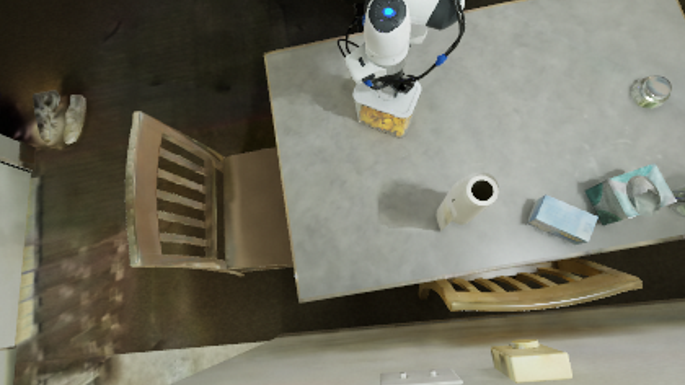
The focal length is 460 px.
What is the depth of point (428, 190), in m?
1.251
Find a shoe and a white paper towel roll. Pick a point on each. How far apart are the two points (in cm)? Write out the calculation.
Shoe: pixel (69, 134), depth ≈ 222.0 cm
White paper towel roll: pixel (473, 188), depth ≈ 104.2 cm
Offset in the image plane ≈ 158.6 cm
Depth offset = 222.0 - 104.2 = 117.8 cm
Straight-line distance = √(offset in the image plane² + depth offset²) = √(158.6² + 117.8²) = 197.6 cm
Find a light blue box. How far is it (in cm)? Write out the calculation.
Location: (561, 219)
Edges: (555, 236), (569, 204)
Apparent size = √((569 - 555)² + (236 - 204)²) = 35 px
Real size ≈ 9.1 cm
Distance from the camera = focal length · real size / apparent size = 460 · 9.1 / 35 = 119.6 cm
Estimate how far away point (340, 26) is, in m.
2.278
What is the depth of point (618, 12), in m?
1.322
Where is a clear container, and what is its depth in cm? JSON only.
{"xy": [393, 123], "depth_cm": 119.9}
